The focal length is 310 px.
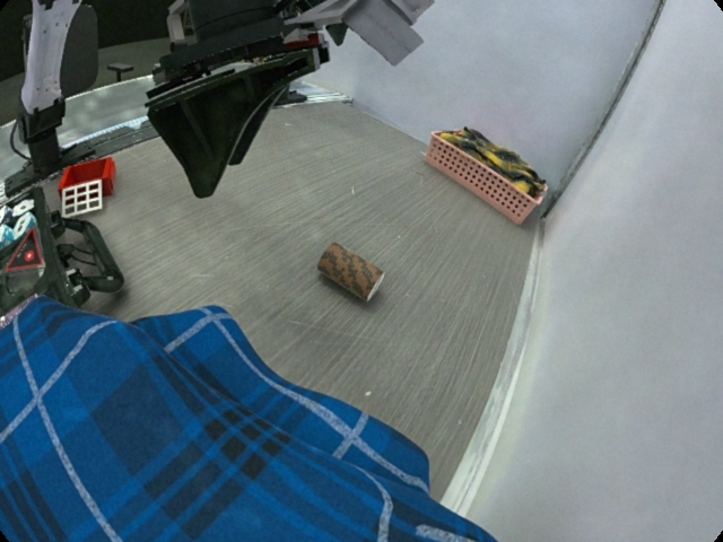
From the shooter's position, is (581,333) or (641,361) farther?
(581,333)

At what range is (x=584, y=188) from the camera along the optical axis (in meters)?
0.52

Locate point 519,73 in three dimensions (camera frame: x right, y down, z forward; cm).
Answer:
(42.9, -53.6, 63.7)

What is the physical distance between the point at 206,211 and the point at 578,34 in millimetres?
943

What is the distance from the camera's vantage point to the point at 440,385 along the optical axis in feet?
0.97

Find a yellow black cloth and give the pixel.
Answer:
(528, 180)

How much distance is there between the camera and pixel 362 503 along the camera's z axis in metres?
0.08

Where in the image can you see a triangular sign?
(28, 254)

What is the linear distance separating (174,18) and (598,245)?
1525 mm

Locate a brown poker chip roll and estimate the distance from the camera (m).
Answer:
(343, 272), 0.329 m

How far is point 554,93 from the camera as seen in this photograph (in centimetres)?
61.0

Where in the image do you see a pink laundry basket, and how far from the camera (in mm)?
(462, 181), 660 mm

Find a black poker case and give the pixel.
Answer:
[71, 295]

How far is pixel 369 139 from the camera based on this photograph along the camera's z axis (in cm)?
70.9

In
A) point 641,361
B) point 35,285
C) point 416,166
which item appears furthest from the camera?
point 416,166

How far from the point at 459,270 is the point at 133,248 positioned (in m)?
0.44

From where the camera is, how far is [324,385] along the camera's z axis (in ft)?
0.87

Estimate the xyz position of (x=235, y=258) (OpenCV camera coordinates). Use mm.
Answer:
(-147, -15, 337)

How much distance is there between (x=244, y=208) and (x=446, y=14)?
808mm

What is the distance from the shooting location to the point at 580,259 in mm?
369

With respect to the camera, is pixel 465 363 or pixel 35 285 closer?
pixel 35 285

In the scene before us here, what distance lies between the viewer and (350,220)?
448 mm
